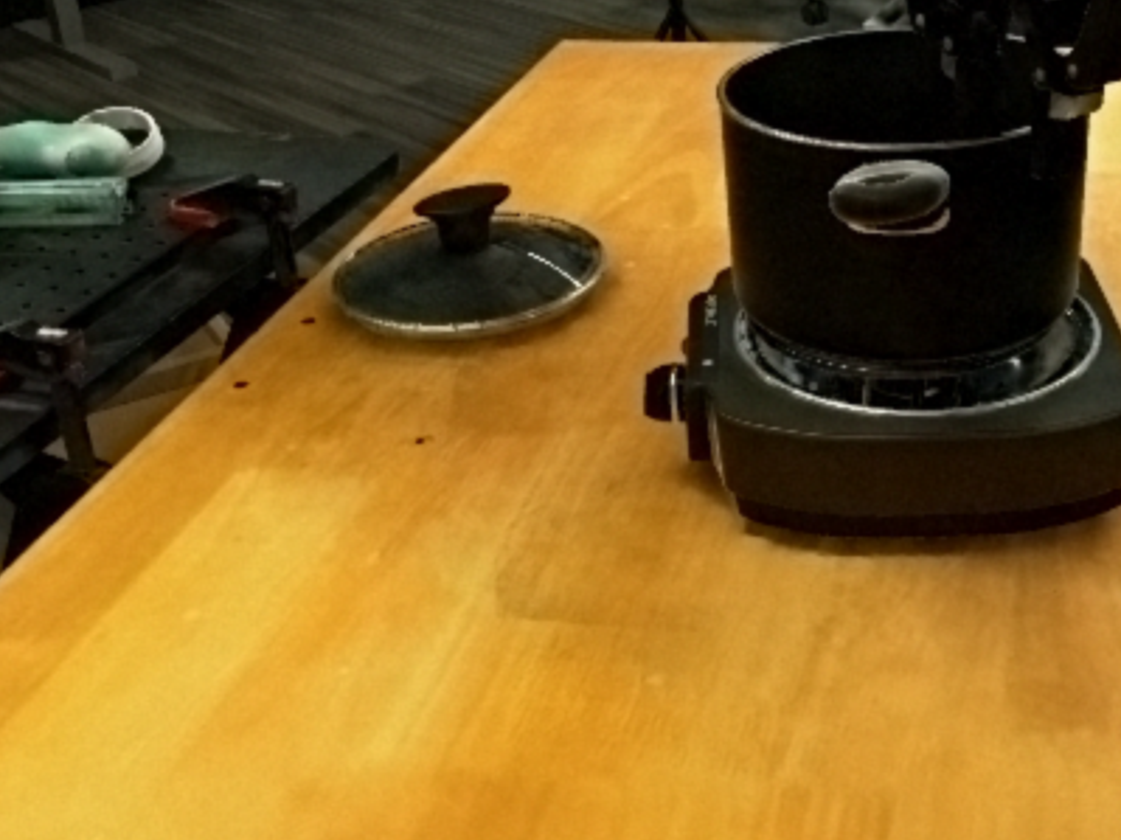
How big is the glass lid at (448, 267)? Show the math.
True size ≈ 16.5 cm
Edges: (332, 291), (595, 238)
Apparent size = sqrt((595 - 332)^2 + (291 - 238)^2) = 268 px
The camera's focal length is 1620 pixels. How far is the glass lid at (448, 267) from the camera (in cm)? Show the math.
Distance from the camera = focal length * true size / apparent size = 1620 * 16.5 / 268 = 99.7 cm
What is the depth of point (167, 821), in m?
0.591
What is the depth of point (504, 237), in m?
0.985
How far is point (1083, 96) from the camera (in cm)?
60.8
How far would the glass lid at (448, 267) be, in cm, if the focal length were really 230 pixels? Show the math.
Distance from the camera = focal length * true size / apparent size = 230 * 16.5 / 268 = 14.2 cm
